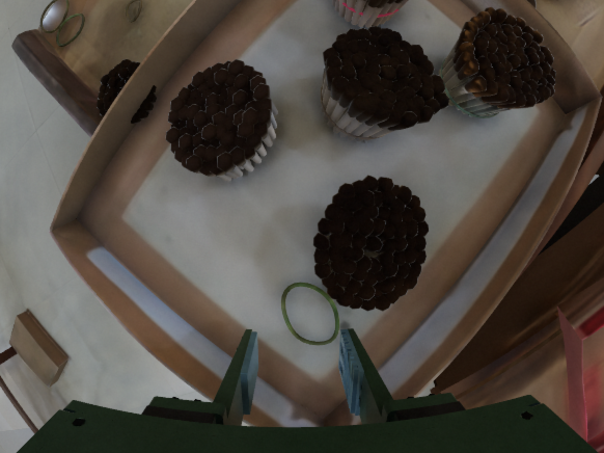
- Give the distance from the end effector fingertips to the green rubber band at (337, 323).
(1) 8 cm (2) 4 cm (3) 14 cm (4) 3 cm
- (2)
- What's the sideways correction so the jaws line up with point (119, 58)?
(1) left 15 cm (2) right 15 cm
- (1)
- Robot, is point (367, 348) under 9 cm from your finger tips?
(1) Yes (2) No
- (1)
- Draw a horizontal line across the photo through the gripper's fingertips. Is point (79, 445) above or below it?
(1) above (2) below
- (2)
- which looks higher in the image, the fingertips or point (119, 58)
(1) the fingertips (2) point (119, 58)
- (2)
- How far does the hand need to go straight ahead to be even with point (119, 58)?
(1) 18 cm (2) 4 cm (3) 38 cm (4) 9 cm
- (4)
